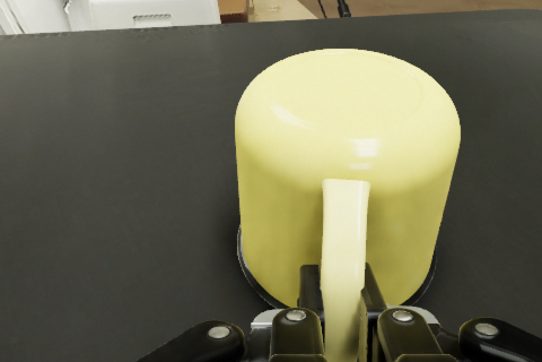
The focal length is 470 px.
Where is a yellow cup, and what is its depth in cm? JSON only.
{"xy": [369, 141], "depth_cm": 15.2}
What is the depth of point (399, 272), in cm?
18.1
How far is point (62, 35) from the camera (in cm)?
41.3
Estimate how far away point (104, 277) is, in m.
0.212
